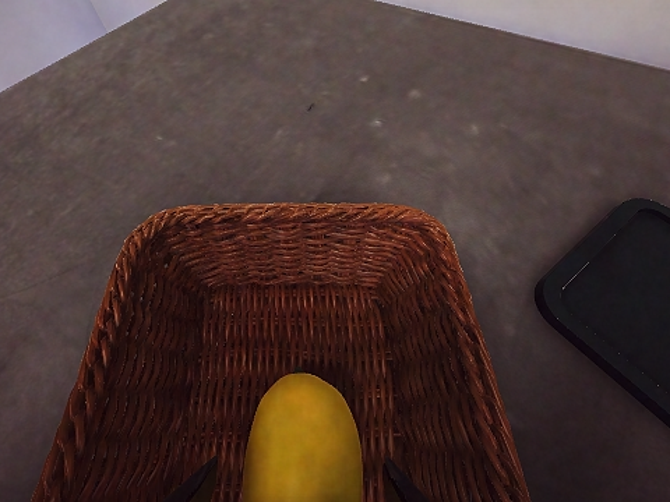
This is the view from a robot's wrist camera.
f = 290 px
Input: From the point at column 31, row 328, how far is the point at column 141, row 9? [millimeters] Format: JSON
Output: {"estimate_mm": 872}
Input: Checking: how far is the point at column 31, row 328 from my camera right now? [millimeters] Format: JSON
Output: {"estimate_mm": 198}
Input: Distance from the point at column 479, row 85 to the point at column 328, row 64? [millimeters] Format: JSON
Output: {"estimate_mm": 185}
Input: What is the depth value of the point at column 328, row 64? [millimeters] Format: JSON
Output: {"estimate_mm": 375}
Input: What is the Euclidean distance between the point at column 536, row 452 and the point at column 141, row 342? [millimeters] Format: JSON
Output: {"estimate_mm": 236}
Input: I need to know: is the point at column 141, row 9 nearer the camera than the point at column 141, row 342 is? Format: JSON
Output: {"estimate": false}
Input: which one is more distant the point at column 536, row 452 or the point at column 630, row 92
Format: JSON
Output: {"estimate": "point at column 630, row 92"}
